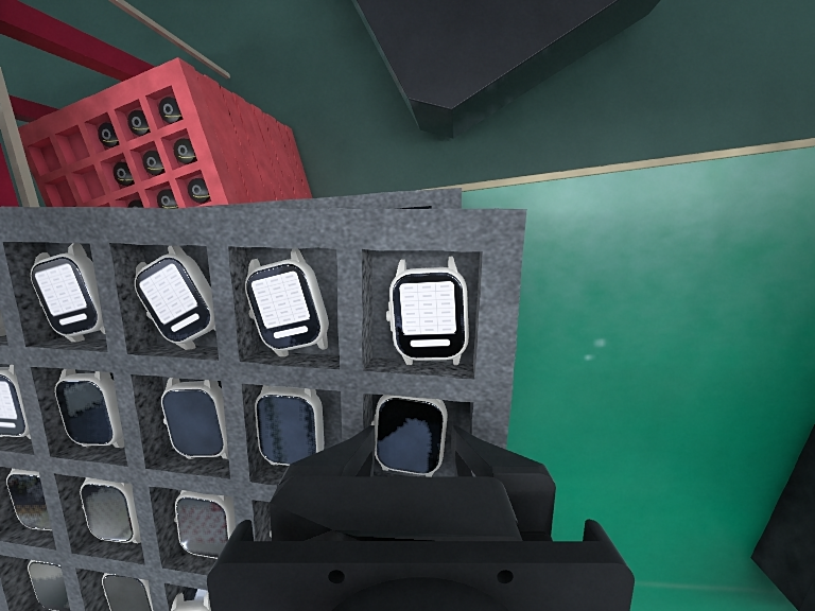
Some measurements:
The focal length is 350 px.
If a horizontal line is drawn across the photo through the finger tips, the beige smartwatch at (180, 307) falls above it.
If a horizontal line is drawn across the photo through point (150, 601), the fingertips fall above it.
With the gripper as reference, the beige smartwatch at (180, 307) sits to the left.
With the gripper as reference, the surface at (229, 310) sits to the left.
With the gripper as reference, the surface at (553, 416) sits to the right.
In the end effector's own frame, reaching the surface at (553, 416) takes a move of 9.9 cm right, 1.8 cm down and 5.3 cm forward.
